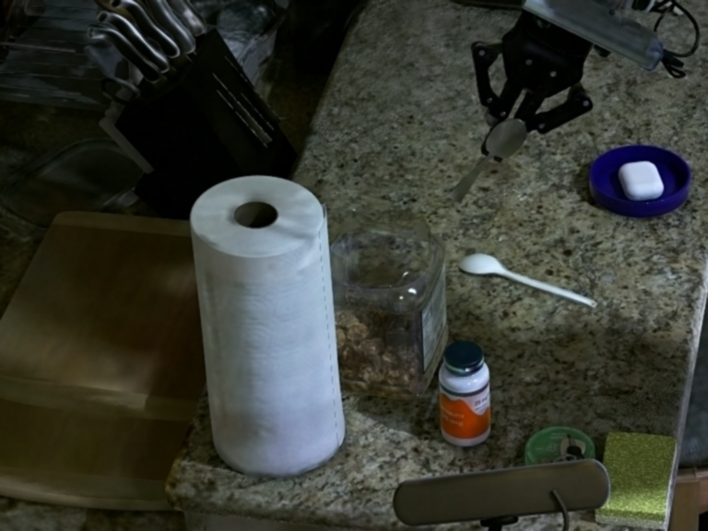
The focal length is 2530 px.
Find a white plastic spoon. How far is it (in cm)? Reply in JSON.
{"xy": [490, 263], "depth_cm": 279.6}
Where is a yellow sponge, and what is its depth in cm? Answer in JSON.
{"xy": [639, 487], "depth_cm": 248.4}
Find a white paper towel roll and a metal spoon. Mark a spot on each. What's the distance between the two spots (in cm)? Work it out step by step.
White paper towel roll: pixel (273, 232), depth: about 241.1 cm
Metal spoon: pixel (515, 129), depth: about 238.9 cm
Difference across the image: about 25.0 cm
Depth difference = 241.1 - 238.9 = 2.2 cm
Total distance = sqrt(difference across the image^2 + depth difference^2) = sqrt(25.0^2 + 2.2^2) = 25.1 cm
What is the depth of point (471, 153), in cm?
298.8
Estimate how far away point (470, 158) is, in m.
2.98
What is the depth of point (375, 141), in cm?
301.8
